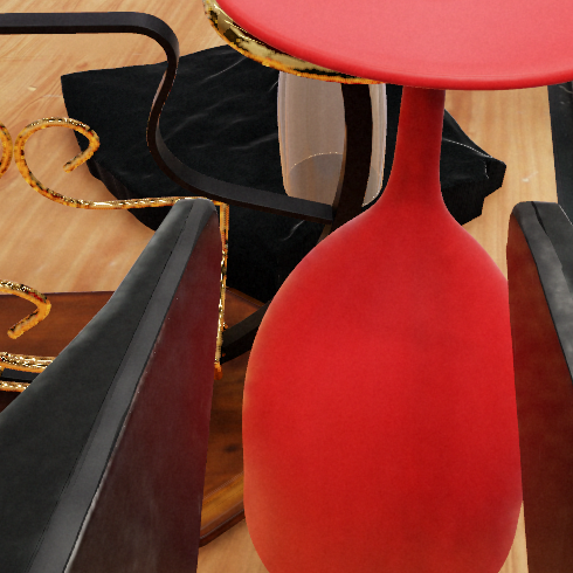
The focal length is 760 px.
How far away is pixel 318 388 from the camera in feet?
0.551

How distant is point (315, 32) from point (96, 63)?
55.9cm

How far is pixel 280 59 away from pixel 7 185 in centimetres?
44.4

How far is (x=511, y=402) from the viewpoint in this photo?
0.560 ft

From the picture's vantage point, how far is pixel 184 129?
0.493 metres

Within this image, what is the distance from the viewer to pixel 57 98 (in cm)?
58.5

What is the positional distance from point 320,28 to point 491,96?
48.6cm

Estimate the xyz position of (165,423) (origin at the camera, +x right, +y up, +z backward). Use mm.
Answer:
(-15, -17, -100)

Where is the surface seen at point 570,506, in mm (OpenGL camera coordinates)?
(34, -26, -90)

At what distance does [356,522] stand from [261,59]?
111 millimetres

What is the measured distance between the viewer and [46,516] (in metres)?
0.078

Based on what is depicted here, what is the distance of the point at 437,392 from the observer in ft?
0.528

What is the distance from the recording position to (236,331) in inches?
13.65

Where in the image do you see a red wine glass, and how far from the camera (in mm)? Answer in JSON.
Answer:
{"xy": [428, 389], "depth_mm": 160}

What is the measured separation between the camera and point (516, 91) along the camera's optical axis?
55.5 cm
